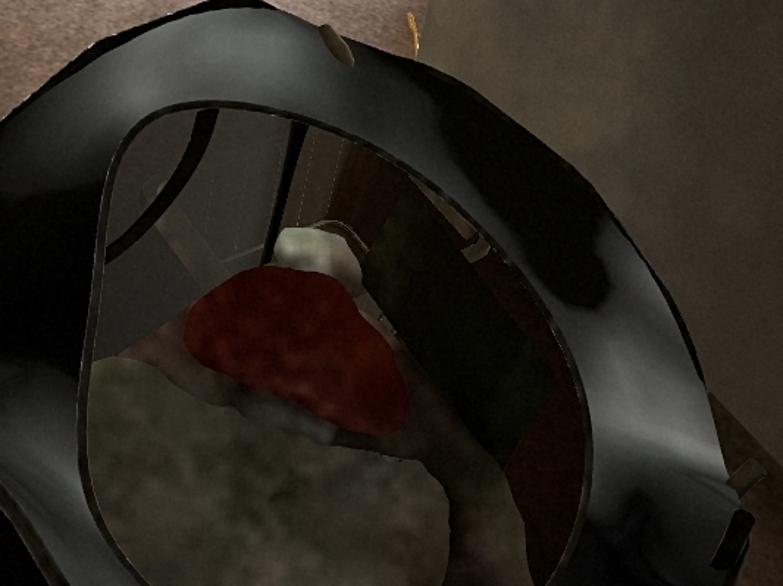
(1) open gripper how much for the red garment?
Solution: roughly 78 mm
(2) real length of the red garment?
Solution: 126 mm.
